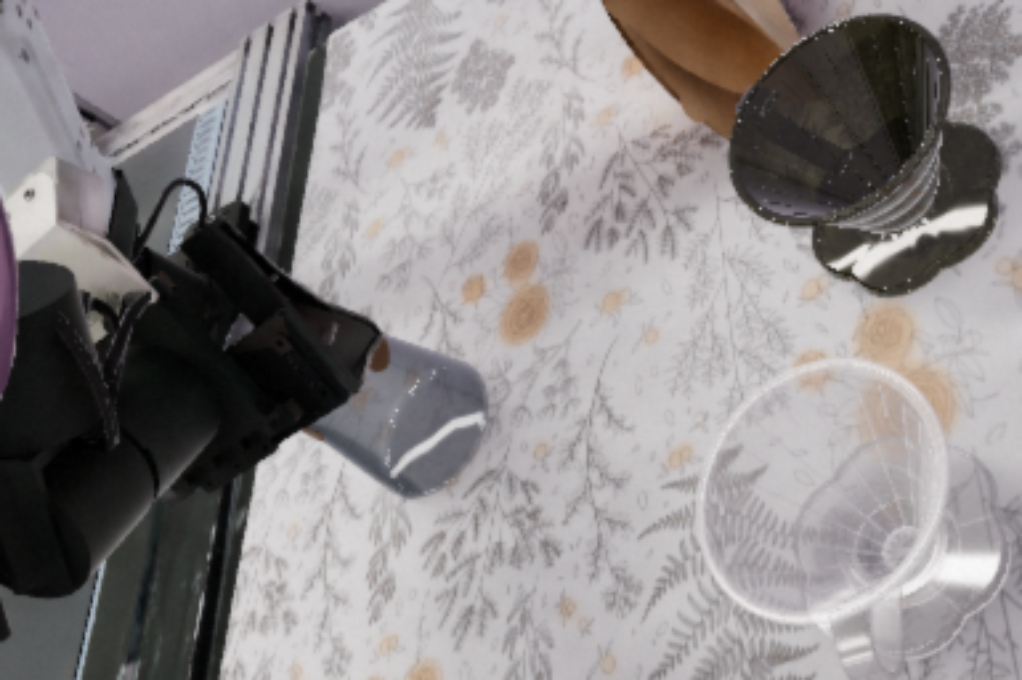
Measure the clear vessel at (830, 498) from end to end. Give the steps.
Physical size ≈ 12.5 cm
Edges: (738, 406), (960, 629)
Size in pixels = sqrt((960 - 738)^2 + (629 - 406)^2) = 315 px
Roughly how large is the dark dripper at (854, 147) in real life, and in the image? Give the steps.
Physical size ≈ 12.5 cm
Edges: (796, 44), (930, 281)
Size in pixels = sqrt((930 - 796)^2 + (281 - 44)^2) = 272 px
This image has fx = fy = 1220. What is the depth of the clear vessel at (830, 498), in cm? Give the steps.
Distance = focal length * physical size / size in pixels = 1220 * 12.5 / 315 = 48.4 cm
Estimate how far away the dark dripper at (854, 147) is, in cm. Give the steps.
Distance = focal length * physical size / size in pixels = 1220 * 12.5 / 272 = 56.1 cm
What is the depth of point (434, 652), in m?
0.66
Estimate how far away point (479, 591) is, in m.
0.66
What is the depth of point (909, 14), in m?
0.64
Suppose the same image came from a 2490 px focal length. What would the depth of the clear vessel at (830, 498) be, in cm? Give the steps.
Distance = focal length * physical size / size in pixels = 2490 * 12.5 / 315 = 98.8 cm
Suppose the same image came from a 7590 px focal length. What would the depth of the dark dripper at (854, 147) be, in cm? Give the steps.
Distance = focal length * physical size / size in pixels = 7590 * 12.5 / 272 = 348.8 cm
